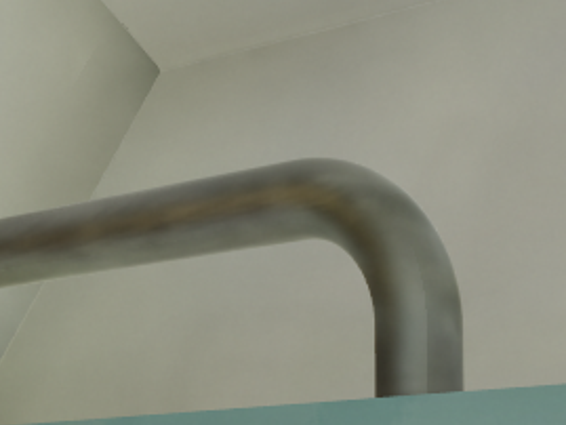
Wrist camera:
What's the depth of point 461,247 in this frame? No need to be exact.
135 centimetres.
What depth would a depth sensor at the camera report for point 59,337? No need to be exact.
164 centimetres.
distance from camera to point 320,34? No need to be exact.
176 centimetres.
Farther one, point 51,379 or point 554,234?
Point 51,379.
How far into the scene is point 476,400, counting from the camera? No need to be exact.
21 centimetres.
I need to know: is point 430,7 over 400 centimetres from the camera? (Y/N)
N.
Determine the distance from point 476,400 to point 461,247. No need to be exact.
115 centimetres.
